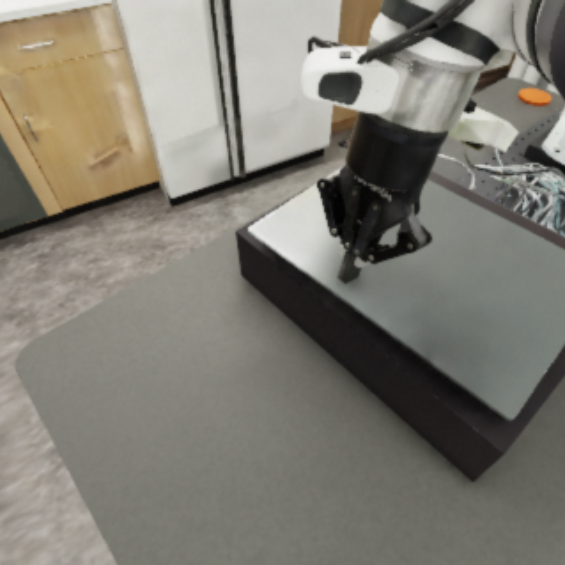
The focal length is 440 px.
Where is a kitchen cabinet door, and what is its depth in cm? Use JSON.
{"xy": [71, 119], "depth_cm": 170.8}
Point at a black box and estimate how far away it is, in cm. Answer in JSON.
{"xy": [335, 330], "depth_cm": 52.5}
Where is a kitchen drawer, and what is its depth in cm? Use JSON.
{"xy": [73, 36], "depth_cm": 152.0}
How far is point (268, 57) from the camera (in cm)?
176.7
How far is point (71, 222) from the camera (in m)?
2.064
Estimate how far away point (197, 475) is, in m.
0.479
